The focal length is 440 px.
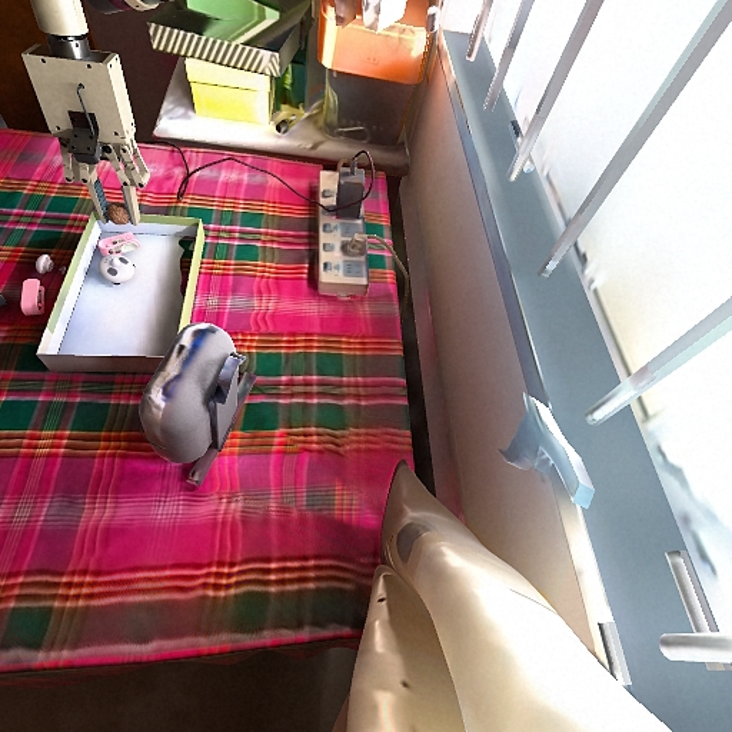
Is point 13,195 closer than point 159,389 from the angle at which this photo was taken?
No

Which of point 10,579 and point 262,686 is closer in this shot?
point 10,579

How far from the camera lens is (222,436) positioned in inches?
19.87

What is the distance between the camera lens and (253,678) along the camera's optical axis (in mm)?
1010

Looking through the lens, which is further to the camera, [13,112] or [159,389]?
[13,112]

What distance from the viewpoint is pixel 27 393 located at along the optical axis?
1.703 ft

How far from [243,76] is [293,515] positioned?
2.530 ft

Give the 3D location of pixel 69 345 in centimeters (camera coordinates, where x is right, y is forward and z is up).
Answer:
(-37.6, 55.8, 2.6)

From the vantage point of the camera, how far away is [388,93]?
0.794 meters

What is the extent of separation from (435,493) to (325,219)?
18.14 inches

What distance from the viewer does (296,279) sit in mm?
673

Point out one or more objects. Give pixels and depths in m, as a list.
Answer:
- silver rounded box (193,372): 0.412 m
- yellow box (248,100): 0.839 m
- striped box (243,50): 0.759 m
- white power strip (333,275): 0.652 m
- dark grey usb charger (350,190): 0.678 m

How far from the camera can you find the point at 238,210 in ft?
2.409

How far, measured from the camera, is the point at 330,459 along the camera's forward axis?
1.741ft

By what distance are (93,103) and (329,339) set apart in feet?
1.245

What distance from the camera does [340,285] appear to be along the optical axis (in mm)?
649

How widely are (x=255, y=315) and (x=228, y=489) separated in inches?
9.78

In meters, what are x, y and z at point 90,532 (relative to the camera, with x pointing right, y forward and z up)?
(-0.282, 0.452, -0.171)
